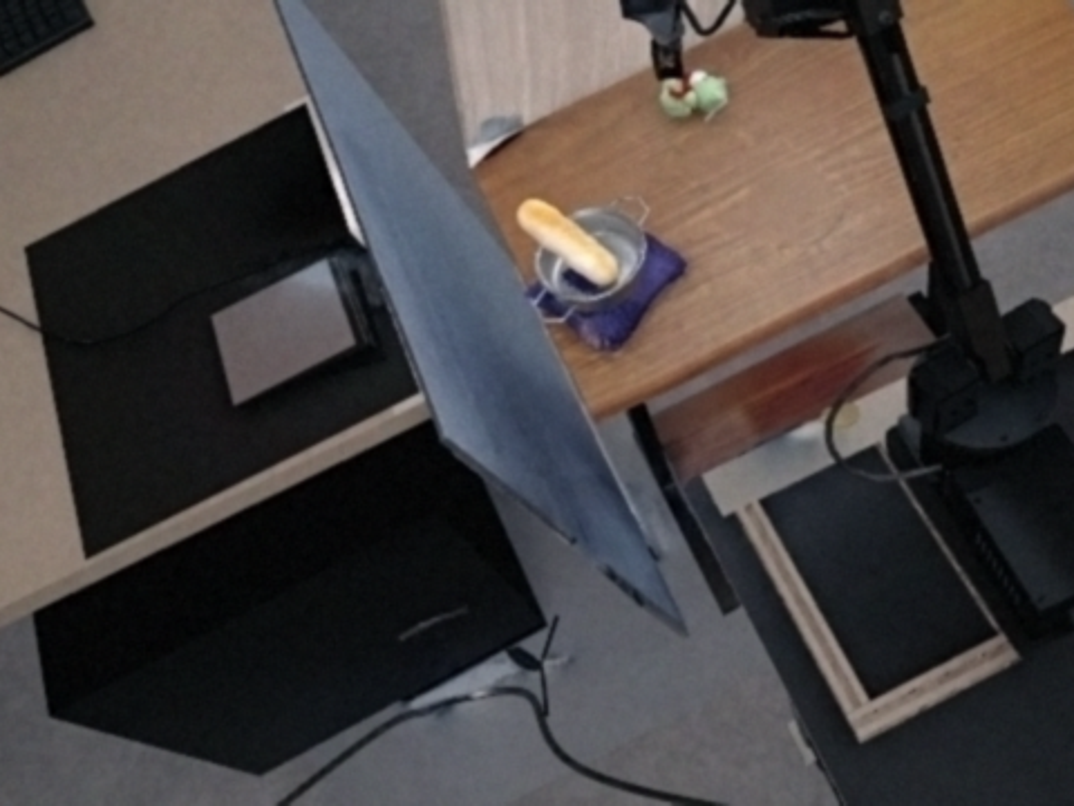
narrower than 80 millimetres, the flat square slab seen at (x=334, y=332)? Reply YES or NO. NO
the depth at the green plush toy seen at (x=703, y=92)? 984 millimetres
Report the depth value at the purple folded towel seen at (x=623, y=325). 879 millimetres
